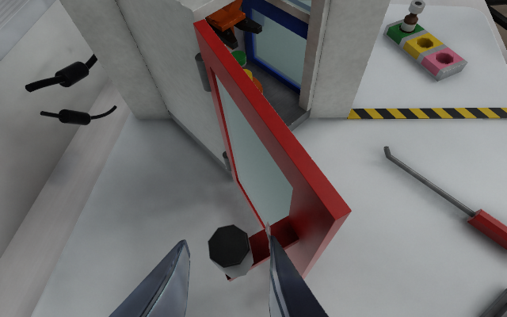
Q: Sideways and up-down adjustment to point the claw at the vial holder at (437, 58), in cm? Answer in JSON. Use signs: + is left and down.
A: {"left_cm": -23.5, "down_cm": -2.9}
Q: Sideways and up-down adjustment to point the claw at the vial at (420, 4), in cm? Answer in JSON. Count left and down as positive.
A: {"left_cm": -20.8, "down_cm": -8.6}
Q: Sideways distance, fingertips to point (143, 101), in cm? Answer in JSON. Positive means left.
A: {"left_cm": 10.6}
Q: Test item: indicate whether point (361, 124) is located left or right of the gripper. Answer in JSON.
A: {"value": "right"}
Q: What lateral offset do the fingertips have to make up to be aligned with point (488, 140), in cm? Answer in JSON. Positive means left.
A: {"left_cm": -25.0}
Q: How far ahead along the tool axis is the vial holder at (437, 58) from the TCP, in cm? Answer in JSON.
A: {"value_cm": 27.8}
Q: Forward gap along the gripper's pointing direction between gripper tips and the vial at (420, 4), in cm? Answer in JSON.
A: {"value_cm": 29.8}
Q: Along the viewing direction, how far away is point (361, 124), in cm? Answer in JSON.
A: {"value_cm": 30.6}
